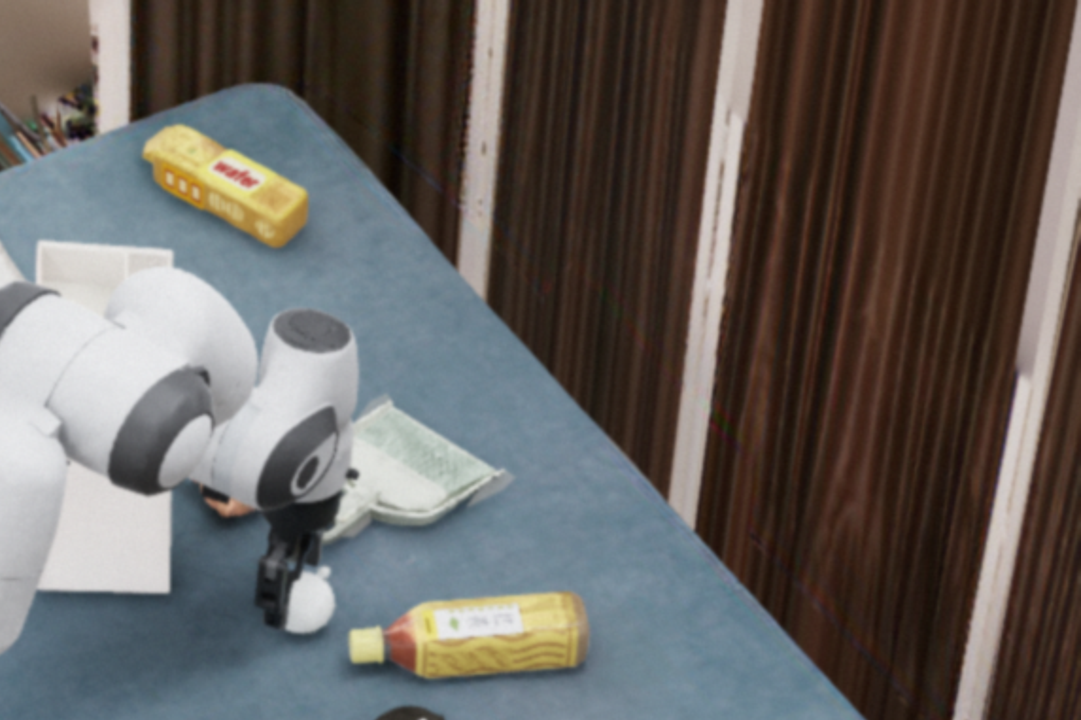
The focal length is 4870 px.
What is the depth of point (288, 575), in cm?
441.7
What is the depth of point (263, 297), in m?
4.810
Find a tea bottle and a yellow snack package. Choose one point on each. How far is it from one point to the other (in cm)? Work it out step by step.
Tea bottle: pixel (467, 634), depth: about 443.9 cm
Yellow snack package: pixel (178, 154), depth: about 487.8 cm
Difference in the image plane: about 55.9 cm
Depth difference = 487.8 - 443.9 = 43.9 cm
Total distance = sqrt(difference in the image plane^2 + depth difference^2) = sqrt(55.9^2 + 43.9^2) = 71.1 cm
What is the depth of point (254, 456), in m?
4.197
